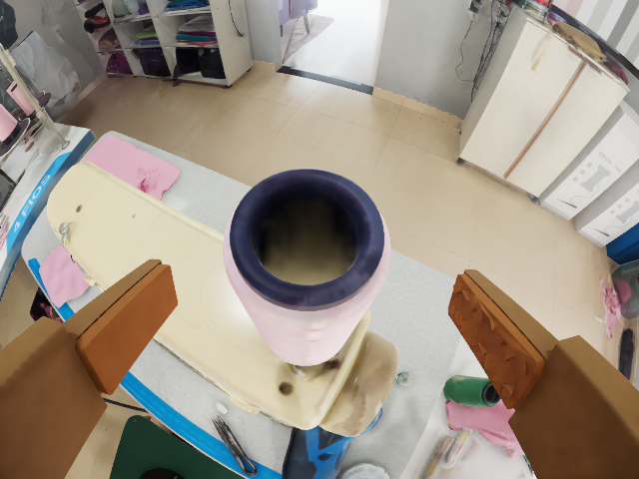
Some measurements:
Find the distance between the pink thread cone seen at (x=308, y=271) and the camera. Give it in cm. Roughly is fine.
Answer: Looks like 13cm.
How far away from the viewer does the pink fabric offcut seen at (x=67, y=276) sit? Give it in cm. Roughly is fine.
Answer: I'd say 37cm.
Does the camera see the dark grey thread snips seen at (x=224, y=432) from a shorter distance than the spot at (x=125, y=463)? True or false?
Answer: true
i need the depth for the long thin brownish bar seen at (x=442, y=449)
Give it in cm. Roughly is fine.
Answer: It's about 30cm away.
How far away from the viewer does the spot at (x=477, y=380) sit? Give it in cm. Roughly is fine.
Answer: I'd say 29cm.
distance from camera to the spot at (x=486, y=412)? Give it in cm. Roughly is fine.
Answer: About 32cm.
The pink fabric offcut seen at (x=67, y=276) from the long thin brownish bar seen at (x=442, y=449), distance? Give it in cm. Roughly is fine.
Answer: It comes to 71cm.
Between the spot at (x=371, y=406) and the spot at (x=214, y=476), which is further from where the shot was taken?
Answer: That's the spot at (x=214, y=476).
